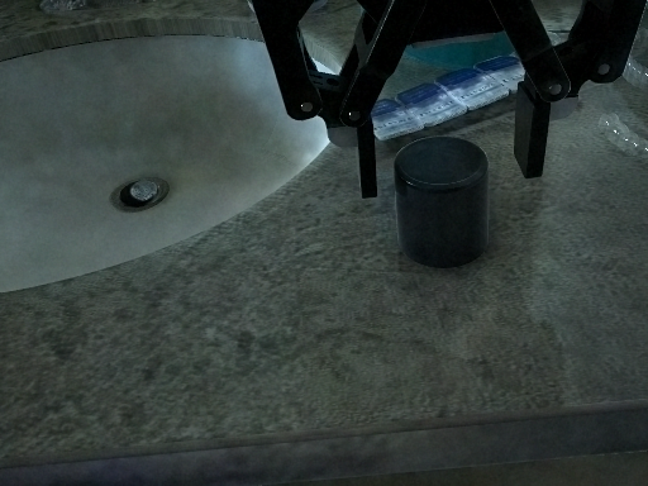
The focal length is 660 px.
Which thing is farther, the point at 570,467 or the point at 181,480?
the point at 570,467

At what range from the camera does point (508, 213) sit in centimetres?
32.9

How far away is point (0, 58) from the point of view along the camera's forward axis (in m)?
0.589

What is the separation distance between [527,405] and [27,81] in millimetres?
549

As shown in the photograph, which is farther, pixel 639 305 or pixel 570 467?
pixel 570 467

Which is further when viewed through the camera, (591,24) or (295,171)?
(295,171)

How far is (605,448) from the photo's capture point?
258 millimetres

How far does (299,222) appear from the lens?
0.343 m

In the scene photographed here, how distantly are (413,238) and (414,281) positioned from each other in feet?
0.065

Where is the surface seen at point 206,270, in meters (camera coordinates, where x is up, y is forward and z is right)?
(-0.013, 0.322, -0.058)

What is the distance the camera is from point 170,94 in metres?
0.632

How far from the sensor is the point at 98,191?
652mm

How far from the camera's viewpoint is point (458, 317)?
0.281 m

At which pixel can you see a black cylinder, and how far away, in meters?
(439,198), 0.278 meters

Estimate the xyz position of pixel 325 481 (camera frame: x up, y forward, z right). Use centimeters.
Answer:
(-11.5, 31.7, 0.1)

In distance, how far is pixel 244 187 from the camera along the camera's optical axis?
612 mm

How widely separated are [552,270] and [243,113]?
0.392m

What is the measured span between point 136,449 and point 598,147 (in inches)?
11.14
